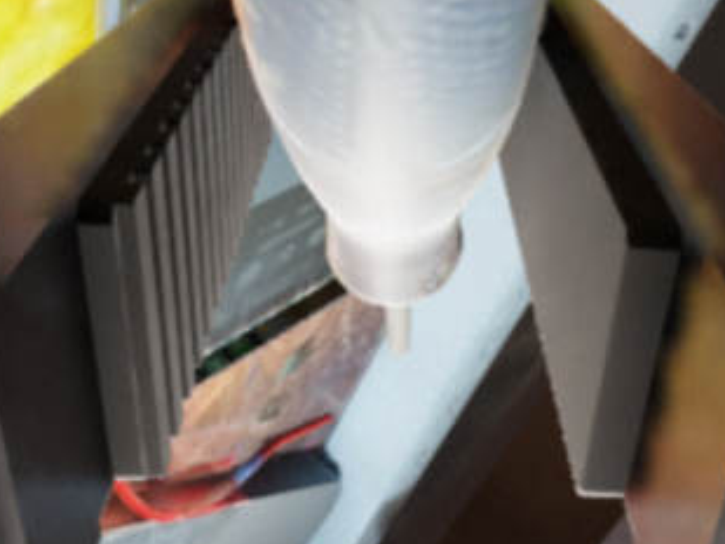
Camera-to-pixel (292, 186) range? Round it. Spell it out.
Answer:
twenty-three centimetres
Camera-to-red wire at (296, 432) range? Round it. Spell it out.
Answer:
thirty-four centimetres
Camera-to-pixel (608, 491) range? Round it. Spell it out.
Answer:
six centimetres
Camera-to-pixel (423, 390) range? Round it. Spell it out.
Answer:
thirty-five centimetres
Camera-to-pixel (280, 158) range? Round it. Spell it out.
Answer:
twenty-one centimetres
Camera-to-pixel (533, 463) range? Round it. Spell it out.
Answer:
eighty-one centimetres
